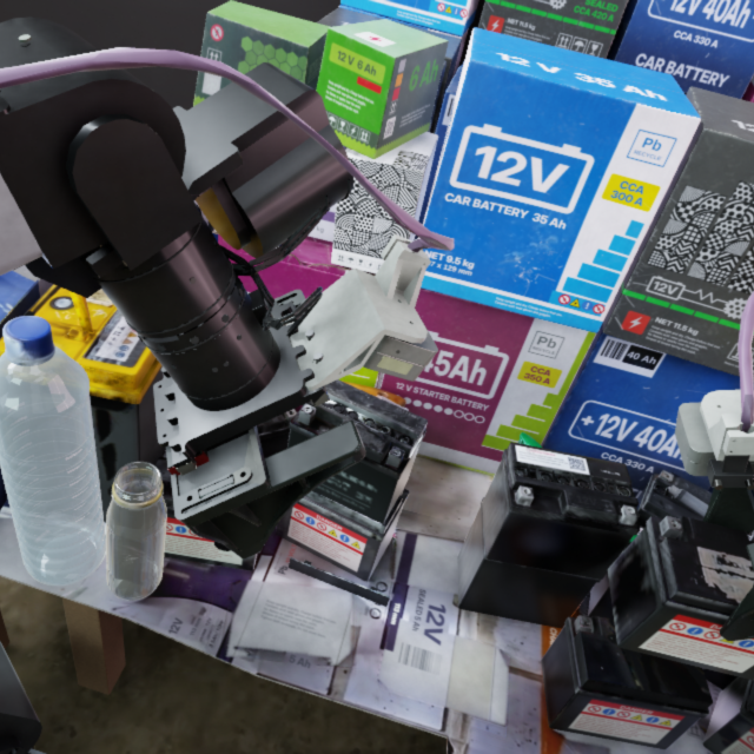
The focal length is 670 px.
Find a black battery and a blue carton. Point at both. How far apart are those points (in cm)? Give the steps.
Black battery: pixel (582, 524), depth ≈ 57.0 cm
Blue carton: pixel (562, 156), depth ≈ 59.5 cm
Difference in the image plane ≈ 32.2 cm
Depth difference = 59.5 - 57.0 = 2.5 cm
Distance = √(difference in the image plane² + depth difference²) = √(32.2² + 2.5²) = 32.3 cm
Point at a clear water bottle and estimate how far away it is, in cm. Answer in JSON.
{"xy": [43, 405], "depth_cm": 49.6}
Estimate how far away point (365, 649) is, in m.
0.638
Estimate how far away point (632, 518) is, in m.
0.567
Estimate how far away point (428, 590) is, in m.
0.700
